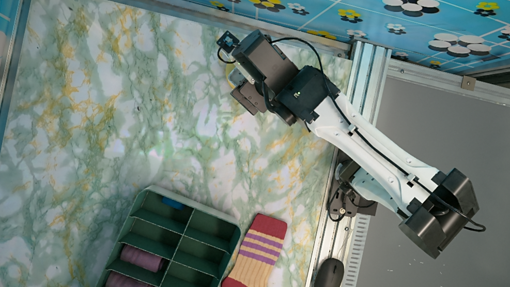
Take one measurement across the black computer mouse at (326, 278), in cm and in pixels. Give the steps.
True span ≈ 6.0 cm
Opposite edges: (316, 275), (340, 283)
Span in the image = √((340 - 316)² + (283 - 275)²) = 25 px
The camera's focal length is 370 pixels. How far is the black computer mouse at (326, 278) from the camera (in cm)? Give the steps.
Distance from the camera = focal length × true span / span in the image = 370 × 6.0 / 25 = 88.8 cm
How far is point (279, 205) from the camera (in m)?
0.869
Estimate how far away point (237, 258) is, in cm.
85.2
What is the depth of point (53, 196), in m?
0.790
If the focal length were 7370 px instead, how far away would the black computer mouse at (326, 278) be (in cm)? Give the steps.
Distance from the camera = focal length × true span / span in the image = 7370 × 6.0 / 25 = 1768.8 cm
